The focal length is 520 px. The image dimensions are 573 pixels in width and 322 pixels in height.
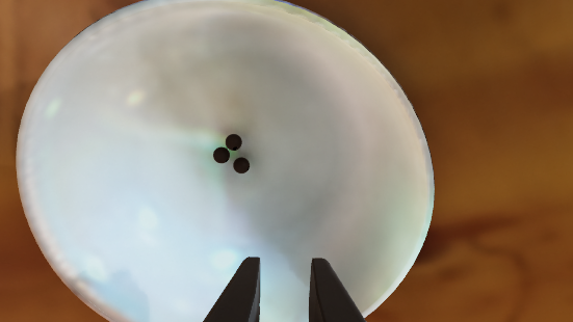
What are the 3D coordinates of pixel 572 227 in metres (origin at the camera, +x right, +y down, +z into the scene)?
(0.104, 0.024, 0.185)

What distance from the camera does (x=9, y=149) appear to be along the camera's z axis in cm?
19.0

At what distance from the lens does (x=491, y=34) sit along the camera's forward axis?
0.528ft

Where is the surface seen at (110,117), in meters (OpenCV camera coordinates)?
(-0.055, -0.014, 0.163)

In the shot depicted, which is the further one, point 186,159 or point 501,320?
point 501,320

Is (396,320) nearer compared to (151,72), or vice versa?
(151,72)

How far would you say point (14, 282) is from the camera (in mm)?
214

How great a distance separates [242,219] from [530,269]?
110 mm

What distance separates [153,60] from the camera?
0.156m

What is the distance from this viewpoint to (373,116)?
153mm

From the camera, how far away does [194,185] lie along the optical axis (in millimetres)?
178

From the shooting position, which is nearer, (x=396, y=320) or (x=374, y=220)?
(x=374, y=220)

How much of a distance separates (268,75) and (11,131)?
0.098 meters

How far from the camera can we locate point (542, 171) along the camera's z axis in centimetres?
17.8

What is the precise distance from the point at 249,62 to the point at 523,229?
0.116 metres

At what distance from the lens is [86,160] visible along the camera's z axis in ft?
0.536

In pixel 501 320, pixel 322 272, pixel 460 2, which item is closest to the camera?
pixel 322 272

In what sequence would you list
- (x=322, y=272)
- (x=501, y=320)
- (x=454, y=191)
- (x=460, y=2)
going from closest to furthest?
(x=322, y=272) < (x=460, y=2) < (x=454, y=191) < (x=501, y=320)

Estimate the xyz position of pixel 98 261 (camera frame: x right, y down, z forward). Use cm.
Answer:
(-5.9, 3.2, 16.6)

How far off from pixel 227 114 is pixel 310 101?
28 millimetres

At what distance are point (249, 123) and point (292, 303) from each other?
0.061 meters

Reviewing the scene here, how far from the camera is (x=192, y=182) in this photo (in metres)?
0.178

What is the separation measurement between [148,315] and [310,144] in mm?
75
